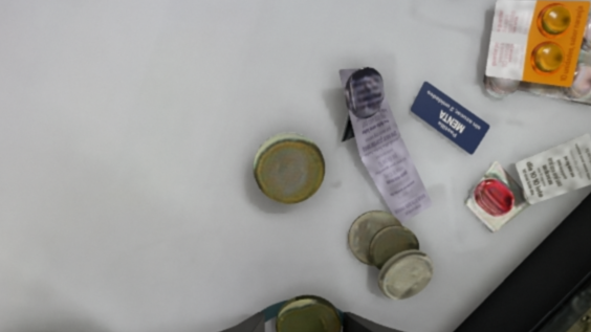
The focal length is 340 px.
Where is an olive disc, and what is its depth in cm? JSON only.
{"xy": [311, 316], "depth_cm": 14.0}
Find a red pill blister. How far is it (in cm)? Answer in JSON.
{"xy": [495, 206], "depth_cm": 13.6}
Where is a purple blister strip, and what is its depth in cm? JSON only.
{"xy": [406, 179], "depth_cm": 13.8}
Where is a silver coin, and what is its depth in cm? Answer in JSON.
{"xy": [416, 266], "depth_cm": 13.7}
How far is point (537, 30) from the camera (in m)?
0.13
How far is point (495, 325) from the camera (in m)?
0.13
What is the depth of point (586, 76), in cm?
13.1
